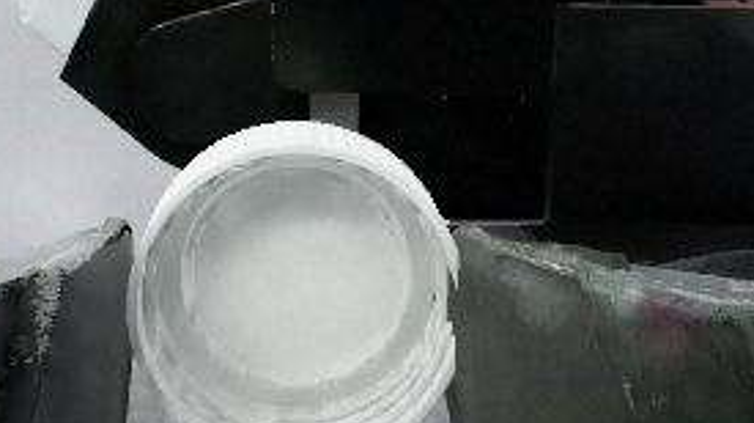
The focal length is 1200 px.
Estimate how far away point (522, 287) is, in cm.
8.9
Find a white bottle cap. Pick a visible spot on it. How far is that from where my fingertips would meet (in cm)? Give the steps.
Where the fingertips would meet: pixel (297, 220), depth ≈ 11.3 cm
White bottle cap: pixel (313, 287), depth ≈ 12.2 cm
Ahead = object depth − fingertip depth = 12.2 − 11.3 = 0.9 cm
Right of the fingertips ≈ 0.2 cm
Down from the fingertips ≈ 0.8 cm
Total distance = √(ahead² + right² + down²) = √(0.9² + 0.2² + 0.8²) = 1.2 cm
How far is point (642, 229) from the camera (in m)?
0.215
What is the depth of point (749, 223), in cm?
22.0
